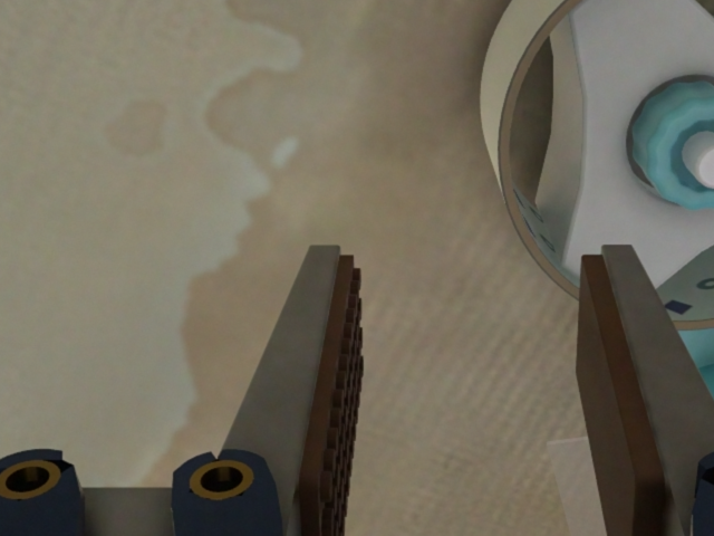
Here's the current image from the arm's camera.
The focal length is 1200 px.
Would lining up on the spot at pixel (x=710, y=207) mean heading right?
yes
What's the remaining forward stroke to the spot at pixel (x=665, y=64)? Use a full sentence.
The approach-axis offset between the TCP and the spot at pixel (x=665, y=64) is 7.5 centimeters.
The distance from the gripper fingertips to the spot at pixel (x=602, y=6) is what? Use a full sentence.
The straight-line distance between the gripper tips and the spot at pixel (x=602, y=6) is 8.5 centimeters.
How should I move — left/right, up/down — so the gripper aims at the spot at pixel (x=665, y=64)? Use a full sentence.
Lining the jaws up with the spot at pixel (x=665, y=64) requires a translation of 4.0 centimeters to the right and 1.5 centimeters up.
